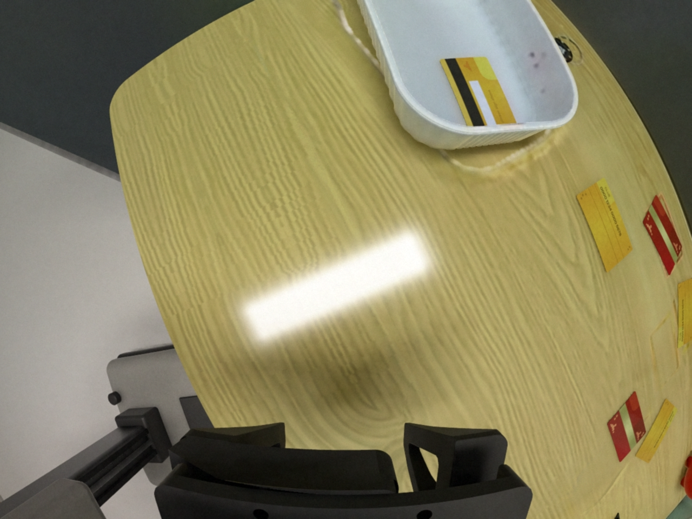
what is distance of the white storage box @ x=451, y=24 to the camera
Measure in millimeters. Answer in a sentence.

From the lens, the white storage box @ x=451, y=24 is about 267 mm away.

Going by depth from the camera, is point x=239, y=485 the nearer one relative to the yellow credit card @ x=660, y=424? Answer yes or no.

Yes.

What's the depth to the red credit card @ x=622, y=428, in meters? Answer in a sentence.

The distance from the camera to the red credit card @ x=622, y=428 is 0.246 m.

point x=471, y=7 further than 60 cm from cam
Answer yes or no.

No.

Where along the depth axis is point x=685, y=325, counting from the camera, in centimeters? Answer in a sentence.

Point x=685, y=325 sits 25.2 cm from the camera.

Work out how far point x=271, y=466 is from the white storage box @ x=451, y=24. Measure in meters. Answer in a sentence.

A straight line from point x=271, y=466 to the white storage box @ x=451, y=24 would be 0.387 m long.

